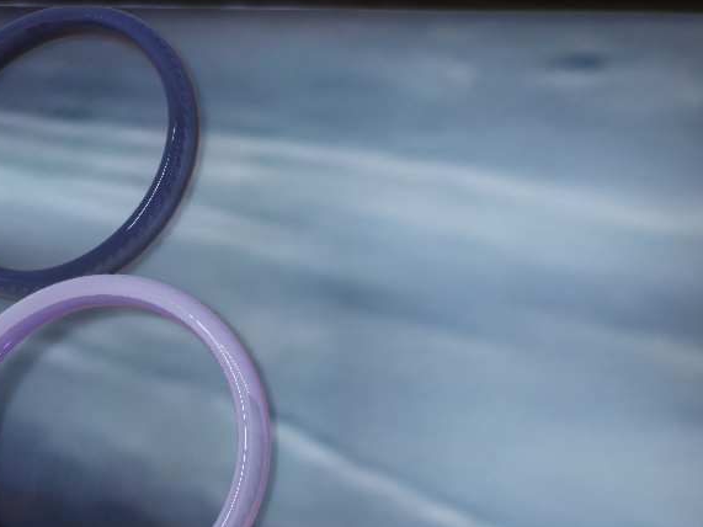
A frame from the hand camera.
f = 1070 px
The estimated depth of the spot at pixel (424, 366) from the camera is 204 mm.
The spot at pixel (59, 346) is at a depth of 226 mm.
Between the spot at pixel (225, 475) and the spot at pixel (72, 150), the one that lies farther from the camera is the spot at pixel (72, 150).
